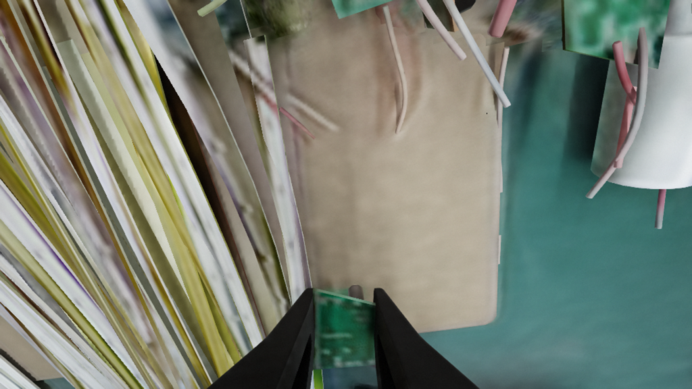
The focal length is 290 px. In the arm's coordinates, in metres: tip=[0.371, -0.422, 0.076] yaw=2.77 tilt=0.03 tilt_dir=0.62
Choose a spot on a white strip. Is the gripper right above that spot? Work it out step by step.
White strip: pixel (3, 362)
Spot straight below the gripper: (345, 258)
Offset right in the image ≈ -0.185 m
Offset up in the image ≈ -0.070 m
Image right, in the arm's axes = (cos(yaw), sin(yaw)) = (cos(2.77), sin(2.77)) = (-0.932, 0.363)
Image up, in the arm's axes = (-sin(yaw), cos(yaw)) = (-0.363, -0.932)
Move = offset right · image right + offset up · image up = -0.185 · (-0.932, 0.363) + (-0.070) · (-0.363, -0.932) = (0.198, -0.002) m
Goal = tip + move = (0.371, -0.422) + (0.198, -0.002) = (0.569, -0.424) m
Distance to move = √(0.198² + (-0.002)²) = 0.198 m
Lined up (within 0.02 m)? 0.198 ≥ 0.02, so no
